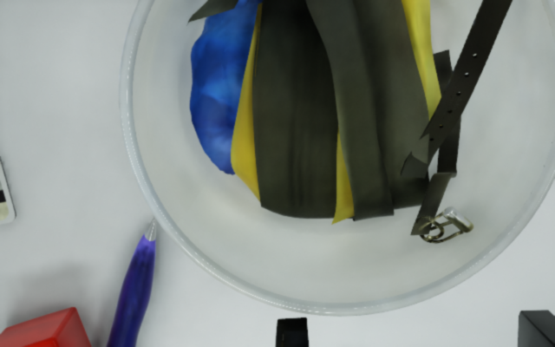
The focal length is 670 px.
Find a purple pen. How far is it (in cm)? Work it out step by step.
Location: (127, 330)
Opposite edges: (123, 280), (152, 287)
Size in pixels = sqrt((152 - 123)^2 + (287 - 280)^2) = 30 px
True size ≈ 1.1 cm
Distance from the camera = focal length * true size / size in pixels = 670 * 1.1 / 30 = 24.6 cm
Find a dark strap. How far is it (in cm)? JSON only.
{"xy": [466, 61], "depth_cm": 17.5}
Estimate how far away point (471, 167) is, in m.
0.207
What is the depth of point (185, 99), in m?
0.216
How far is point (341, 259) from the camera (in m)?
0.202
